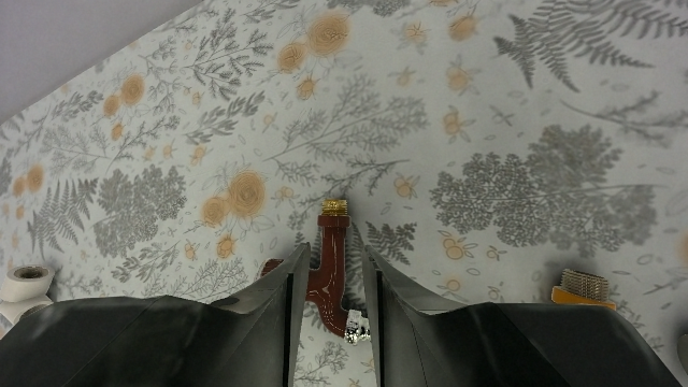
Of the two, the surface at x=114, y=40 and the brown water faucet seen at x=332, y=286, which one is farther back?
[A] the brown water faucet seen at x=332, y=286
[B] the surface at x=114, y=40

[B] the surface at x=114, y=40

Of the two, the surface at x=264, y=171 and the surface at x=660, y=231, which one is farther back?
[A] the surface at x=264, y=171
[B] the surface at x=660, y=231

[A] the surface at x=264, y=171

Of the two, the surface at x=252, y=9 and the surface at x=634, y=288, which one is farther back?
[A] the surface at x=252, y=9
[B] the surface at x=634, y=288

[A] the surface at x=252, y=9

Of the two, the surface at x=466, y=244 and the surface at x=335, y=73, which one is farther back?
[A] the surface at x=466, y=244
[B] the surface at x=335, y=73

[B] the surface at x=335, y=73

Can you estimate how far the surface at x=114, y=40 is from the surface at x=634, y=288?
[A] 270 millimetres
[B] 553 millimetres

[B] 553 millimetres

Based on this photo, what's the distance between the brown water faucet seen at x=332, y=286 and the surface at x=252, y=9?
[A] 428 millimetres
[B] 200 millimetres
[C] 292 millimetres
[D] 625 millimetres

[C] 292 millimetres

